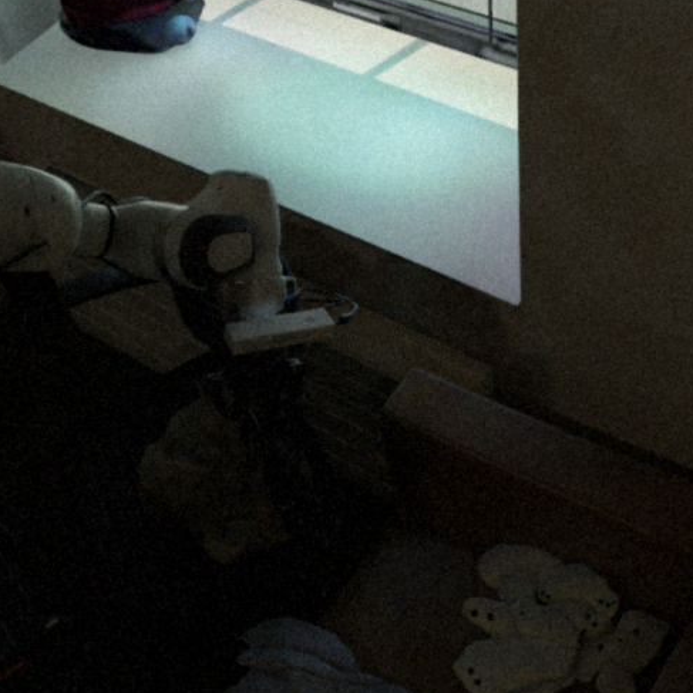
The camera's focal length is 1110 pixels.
### Quick one: the point at (544, 84) or the black chair at (312, 542), which is farther out from the camera?
A. the black chair at (312, 542)
B. the point at (544, 84)
A

### Is the point at (254, 347) nearer than 1 metre to the camera or not?
A. No
B. Yes
A

### Estimate how far from the lens the point at (255, 467) is.
A. 1.29 metres
B. 1.86 metres
B

### Does the camera see the point at (619, 621) at a greater distance than the point at (124, 185)?
A. Yes
B. No
B

### Find the real distance, not the image one, between the black chair at (312, 542) and the point at (254, 347).
A. 0.16 metres
B. 0.29 metres
C. 0.51 metres
D. 0.09 metres
C

### How far apart are the point at (152, 588) and the point at (202, 690) in real space, point to point?
A. 0.42 metres
B. 0.28 metres
C. 0.13 metres
D. 0.19 metres
A

